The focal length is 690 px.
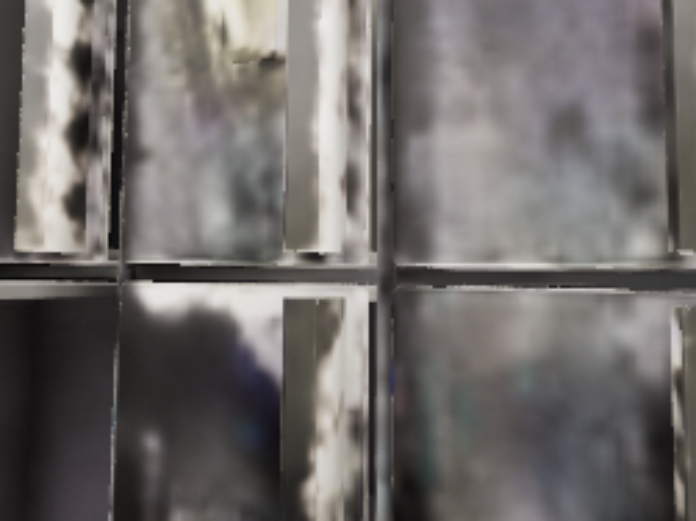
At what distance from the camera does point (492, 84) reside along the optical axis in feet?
0.31

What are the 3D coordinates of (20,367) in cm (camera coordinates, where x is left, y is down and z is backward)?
(7.2, 2.3, -14.6)

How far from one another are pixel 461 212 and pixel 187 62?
0.05 metres

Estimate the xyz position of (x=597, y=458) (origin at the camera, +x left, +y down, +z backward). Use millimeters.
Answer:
(-30, 24, -90)

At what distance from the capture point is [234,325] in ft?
0.33

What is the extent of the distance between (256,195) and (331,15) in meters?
0.03

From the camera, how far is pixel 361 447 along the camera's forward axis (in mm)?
97

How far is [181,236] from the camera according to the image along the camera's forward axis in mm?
104

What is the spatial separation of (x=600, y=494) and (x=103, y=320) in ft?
0.33

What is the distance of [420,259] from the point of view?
95 millimetres

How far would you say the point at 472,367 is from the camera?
0.09m

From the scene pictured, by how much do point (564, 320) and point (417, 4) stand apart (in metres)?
0.05

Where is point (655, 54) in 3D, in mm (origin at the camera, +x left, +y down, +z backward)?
(-38, -26, -89)

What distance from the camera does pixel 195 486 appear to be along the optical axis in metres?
0.10

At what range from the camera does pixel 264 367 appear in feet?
0.33

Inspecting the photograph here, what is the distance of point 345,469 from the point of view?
0.318ft
